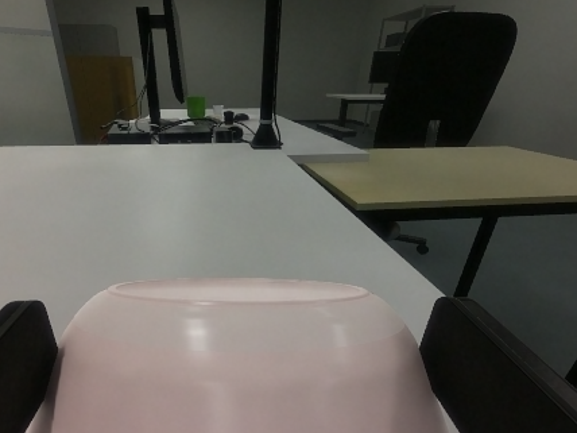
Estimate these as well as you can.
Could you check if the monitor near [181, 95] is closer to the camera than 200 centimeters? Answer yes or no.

yes

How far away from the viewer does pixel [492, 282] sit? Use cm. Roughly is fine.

174 centimeters

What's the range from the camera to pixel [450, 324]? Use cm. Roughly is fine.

7 centimeters

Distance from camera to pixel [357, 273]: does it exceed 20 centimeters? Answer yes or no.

yes

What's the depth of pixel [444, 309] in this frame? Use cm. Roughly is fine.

7 centimeters

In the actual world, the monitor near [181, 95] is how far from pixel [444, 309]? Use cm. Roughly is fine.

106 centimeters

